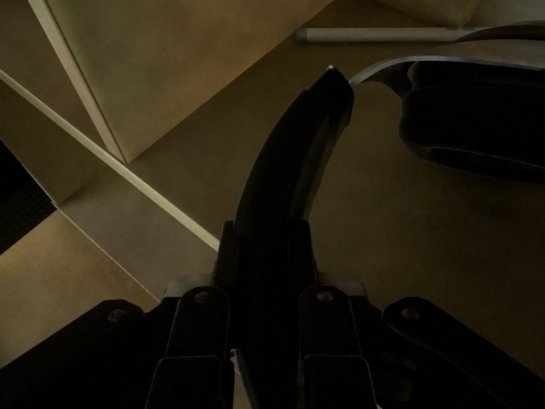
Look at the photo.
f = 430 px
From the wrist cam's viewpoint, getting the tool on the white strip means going up.
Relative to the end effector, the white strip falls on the right.
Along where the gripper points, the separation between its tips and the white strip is 19.7 centimetres.
